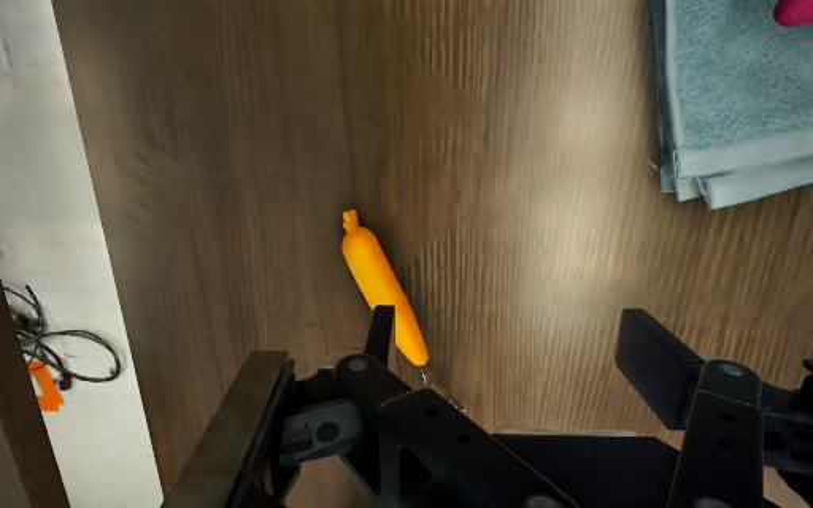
Prompt: Gripper-to-pixel [688, 165] alignment offset, please. Answer in centimetres. Format: JSON Use signs: + is right and up.
Response: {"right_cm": 9.8, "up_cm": 4.8}

Prompt: Horizontally speaking, is the orange handled fork right of the tool tip? Format: JSON
Response: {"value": false}

Prompt: State the up/down offset of pixel [615, 38] from the gripper's pointing line in the end effector's frame. Answer in centimetres. Format: JSON Use signs: + is up.
Response: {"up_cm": 10.6}

Prompt: how far r the fingers from pixel [146, 280]
Answer in centimetres. Format: JSON
Response: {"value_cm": 22.0}

Prompt: How far is the orange handled fork in front of your fingers, counting only the gripper's forward direction (centimetres)? Format: JSON
Response: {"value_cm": 7.5}

Prompt: Please estimate how far pixel [688, 165] lies ahead of the gripper tips along its pointing axis. Answer in centimetres. Format: JSON
Response: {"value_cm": 6.9}

Prompt: Relative to my gripper, is pixel [615, 38] on the left or the right? Format: JSON
Response: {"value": "right"}

Prompt: Determine the axial distance between the fingertips and pixel [615, 38]. Answer in centimetres. Format: JSON
Response: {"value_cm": 8.9}

